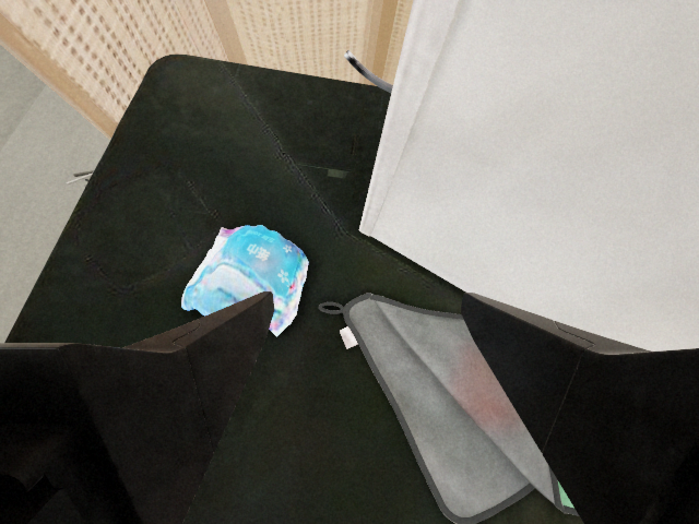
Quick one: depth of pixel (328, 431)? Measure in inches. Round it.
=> approx. 11 inches
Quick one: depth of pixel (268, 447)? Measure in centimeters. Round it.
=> approx. 28 centimeters
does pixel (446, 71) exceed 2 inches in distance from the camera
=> yes
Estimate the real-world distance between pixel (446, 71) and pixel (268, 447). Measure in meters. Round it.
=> approx. 0.38 meters
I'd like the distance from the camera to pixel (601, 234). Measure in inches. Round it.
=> approx. 6 inches
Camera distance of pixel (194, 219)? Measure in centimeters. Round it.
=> approx. 35 centimeters
